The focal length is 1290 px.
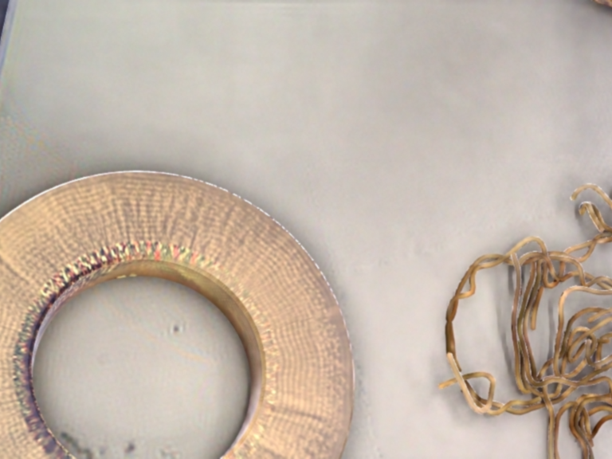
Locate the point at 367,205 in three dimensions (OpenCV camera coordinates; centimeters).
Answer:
(2.2, -0.8, 46.5)

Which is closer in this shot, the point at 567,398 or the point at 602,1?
the point at 567,398

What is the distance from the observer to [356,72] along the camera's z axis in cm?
48.5

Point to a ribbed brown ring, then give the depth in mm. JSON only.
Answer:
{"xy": [300, 402], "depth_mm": 413}

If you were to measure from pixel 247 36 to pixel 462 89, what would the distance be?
0.085 meters

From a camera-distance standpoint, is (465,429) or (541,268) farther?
(541,268)

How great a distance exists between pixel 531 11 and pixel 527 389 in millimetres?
158

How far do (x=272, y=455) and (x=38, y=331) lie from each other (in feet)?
0.272

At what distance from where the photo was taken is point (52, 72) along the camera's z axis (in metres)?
0.453

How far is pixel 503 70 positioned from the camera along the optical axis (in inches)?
19.79

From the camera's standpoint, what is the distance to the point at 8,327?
0.399 meters

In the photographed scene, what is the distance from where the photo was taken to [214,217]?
0.429 meters

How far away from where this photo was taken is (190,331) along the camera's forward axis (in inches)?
16.94

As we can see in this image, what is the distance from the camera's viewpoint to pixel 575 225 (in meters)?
0.485

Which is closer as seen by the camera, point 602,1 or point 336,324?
point 336,324

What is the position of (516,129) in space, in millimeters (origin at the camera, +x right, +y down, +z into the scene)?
(81, -38, 494)

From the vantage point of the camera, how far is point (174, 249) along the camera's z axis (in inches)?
16.63

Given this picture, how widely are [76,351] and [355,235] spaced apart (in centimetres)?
10.8
